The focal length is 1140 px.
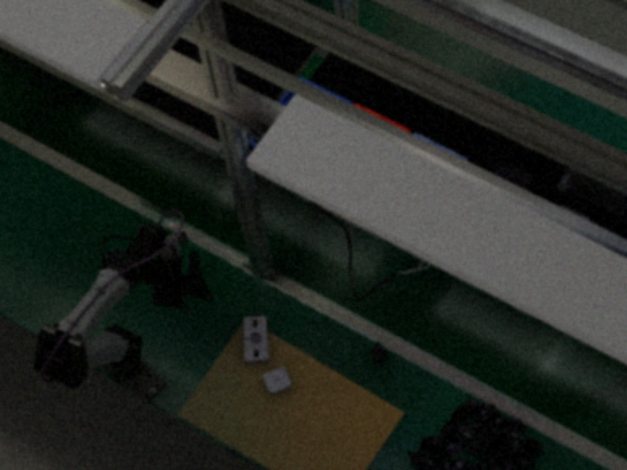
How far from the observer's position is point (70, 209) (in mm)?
2941

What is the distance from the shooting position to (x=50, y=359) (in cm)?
230.9

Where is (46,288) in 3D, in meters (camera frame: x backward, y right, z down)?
(-2.841, -0.657, 0.131)

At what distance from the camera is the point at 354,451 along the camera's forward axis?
260.2 centimetres

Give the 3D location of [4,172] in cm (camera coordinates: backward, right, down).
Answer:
(-300.3, -80.2, -16.3)

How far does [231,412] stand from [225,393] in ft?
0.167

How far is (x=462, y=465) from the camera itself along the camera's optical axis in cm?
254.1

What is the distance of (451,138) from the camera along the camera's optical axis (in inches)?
93.65

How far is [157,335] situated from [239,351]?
0.206 meters

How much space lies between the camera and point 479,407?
2636 mm

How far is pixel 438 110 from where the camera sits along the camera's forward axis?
241.2cm

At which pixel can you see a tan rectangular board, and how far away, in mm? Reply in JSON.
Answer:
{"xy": [285, 440], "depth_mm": 2624}

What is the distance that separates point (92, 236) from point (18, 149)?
0.342m

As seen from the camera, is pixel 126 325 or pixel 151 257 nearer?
pixel 151 257

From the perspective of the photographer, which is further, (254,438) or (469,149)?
(254,438)

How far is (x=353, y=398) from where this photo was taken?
2.661m

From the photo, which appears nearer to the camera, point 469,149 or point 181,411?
point 469,149

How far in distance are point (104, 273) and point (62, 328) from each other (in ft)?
0.512
